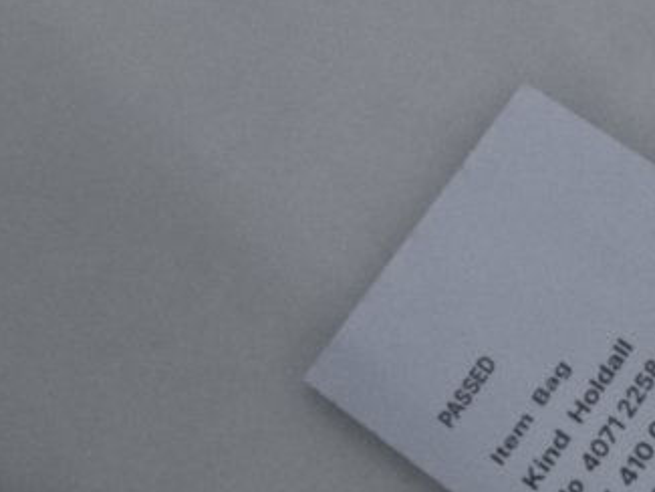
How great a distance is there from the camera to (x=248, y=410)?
0.15 metres

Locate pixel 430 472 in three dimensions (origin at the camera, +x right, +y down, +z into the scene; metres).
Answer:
(0.014, 0.031, 0.136)

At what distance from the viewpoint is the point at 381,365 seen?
142mm

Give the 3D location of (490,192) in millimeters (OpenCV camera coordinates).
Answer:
(24, -8, 143)

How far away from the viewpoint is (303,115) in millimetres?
156

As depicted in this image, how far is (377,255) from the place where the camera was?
0.15m

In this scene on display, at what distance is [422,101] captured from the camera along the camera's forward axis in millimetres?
152

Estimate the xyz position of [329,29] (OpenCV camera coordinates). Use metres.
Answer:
(0.001, -0.034, 0.158)

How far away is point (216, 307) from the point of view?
0.15 m

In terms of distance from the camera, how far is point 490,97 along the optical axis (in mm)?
149

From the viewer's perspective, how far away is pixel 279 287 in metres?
0.15

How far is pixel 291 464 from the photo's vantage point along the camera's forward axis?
0.14 metres
